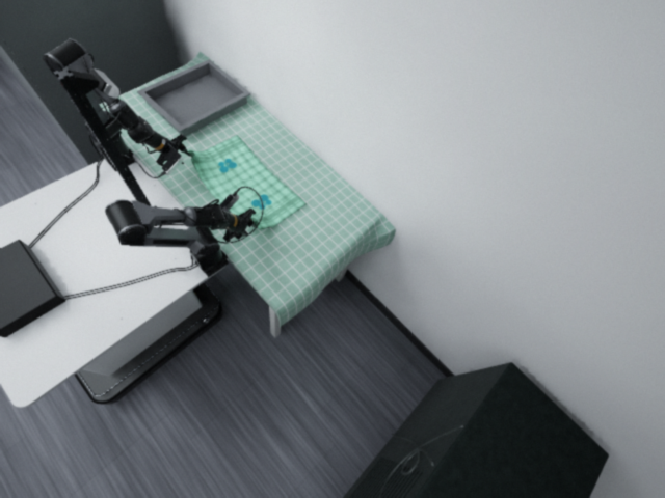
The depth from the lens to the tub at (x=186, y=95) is 155 centimeters.
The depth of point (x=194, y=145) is 143 centimeters.
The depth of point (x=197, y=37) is 167 centimeters.
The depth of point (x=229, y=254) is 123 centimeters.
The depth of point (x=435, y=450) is 118 centimeters.
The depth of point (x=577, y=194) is 81 centimeters.
